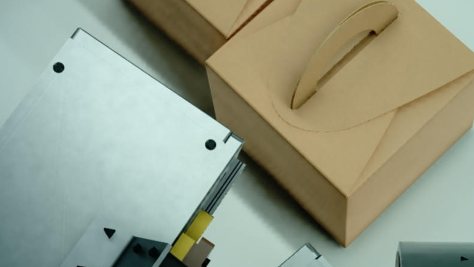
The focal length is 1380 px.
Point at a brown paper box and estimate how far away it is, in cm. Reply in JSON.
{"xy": [296, 96], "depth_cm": 63.3}
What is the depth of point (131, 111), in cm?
55.7
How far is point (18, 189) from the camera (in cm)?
54.3
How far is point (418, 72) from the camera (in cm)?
64.5
